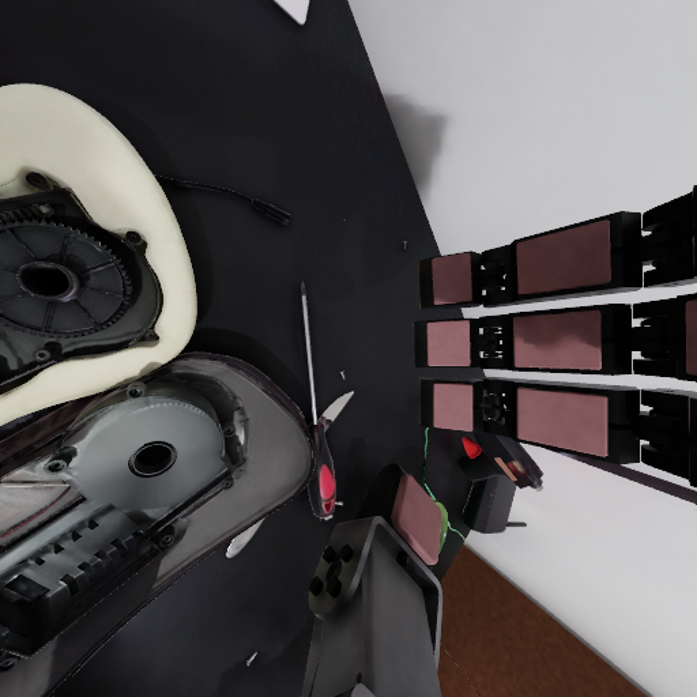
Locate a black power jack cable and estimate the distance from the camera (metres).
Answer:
[257, 203], 0.233 metres

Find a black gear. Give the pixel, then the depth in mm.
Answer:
[80,271], 149 mm

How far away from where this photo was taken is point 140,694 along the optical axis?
0.751ft

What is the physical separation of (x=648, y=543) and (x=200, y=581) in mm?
792

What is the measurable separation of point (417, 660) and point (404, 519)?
0.097 feet

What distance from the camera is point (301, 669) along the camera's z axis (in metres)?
0.32

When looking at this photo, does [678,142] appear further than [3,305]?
Yes

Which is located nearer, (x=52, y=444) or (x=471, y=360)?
(x=471, y=360)

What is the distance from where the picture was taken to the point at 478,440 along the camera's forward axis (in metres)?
0.39

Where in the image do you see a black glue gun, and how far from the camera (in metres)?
(494,454), 0.374 metres

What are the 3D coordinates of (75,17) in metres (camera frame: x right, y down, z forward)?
(-0.184, -0.224, 0.169)

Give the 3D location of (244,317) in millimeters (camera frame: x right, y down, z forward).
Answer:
(-101, -30, 244)

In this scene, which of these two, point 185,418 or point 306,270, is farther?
point 306,270

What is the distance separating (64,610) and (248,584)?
0.16 m

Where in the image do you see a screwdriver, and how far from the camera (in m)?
[326, 505], 0.277 m

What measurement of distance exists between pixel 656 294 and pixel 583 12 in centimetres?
25.0

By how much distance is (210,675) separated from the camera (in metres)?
0.26

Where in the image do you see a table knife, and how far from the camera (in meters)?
(331, 411), 0.303 meters

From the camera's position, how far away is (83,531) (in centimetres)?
17.0

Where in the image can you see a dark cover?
[208,471]

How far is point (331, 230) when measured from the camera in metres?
0.28

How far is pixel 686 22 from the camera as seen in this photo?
163 millimetres

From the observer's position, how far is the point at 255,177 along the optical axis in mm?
236
